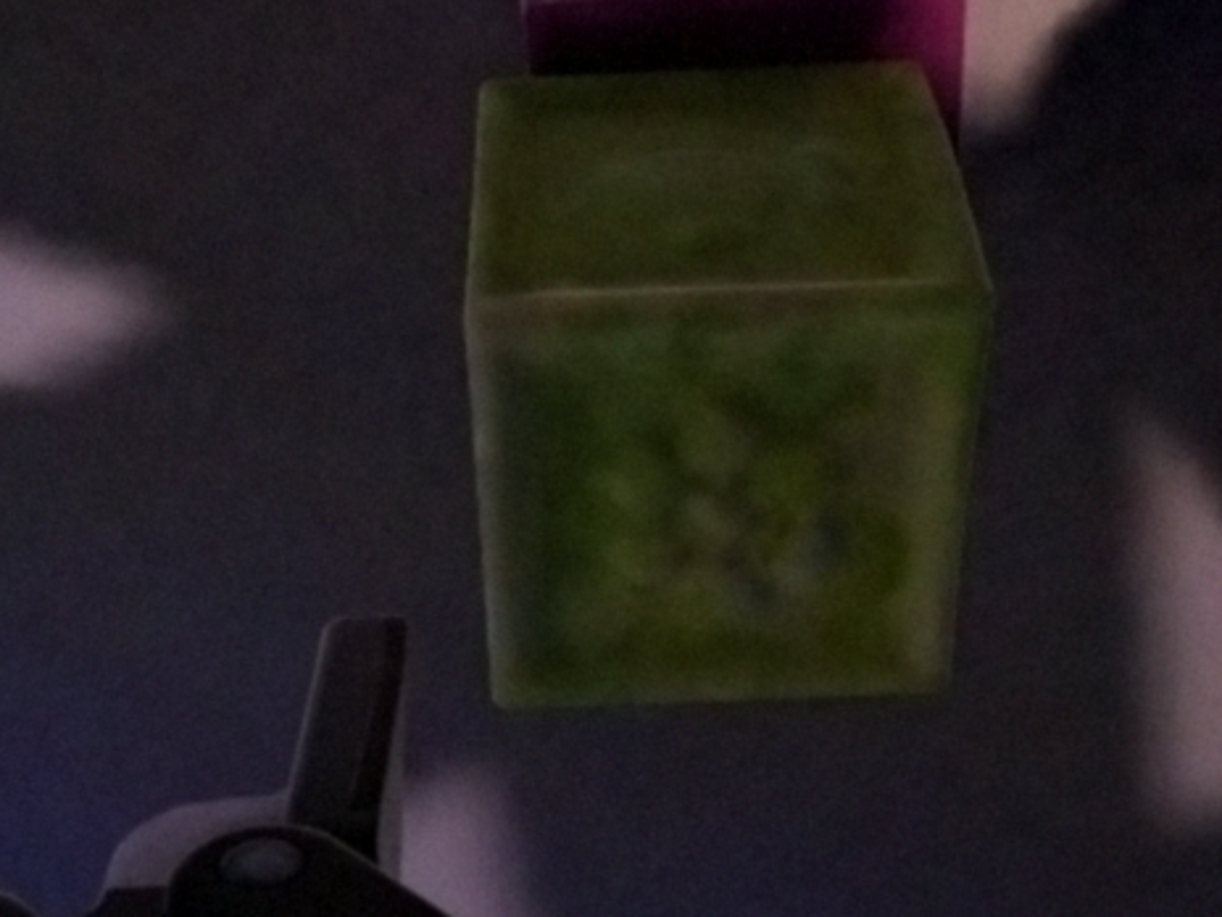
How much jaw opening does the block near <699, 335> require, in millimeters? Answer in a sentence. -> Side to side, the width of the block near <699, 335> is about 52 mm.
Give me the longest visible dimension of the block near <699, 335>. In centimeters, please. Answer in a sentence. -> Lengthwise, the block near <699, 335> comes in at around 7.5 cm.
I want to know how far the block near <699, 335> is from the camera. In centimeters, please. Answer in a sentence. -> The depth of the block near <699, 335> is 18.2 cm.
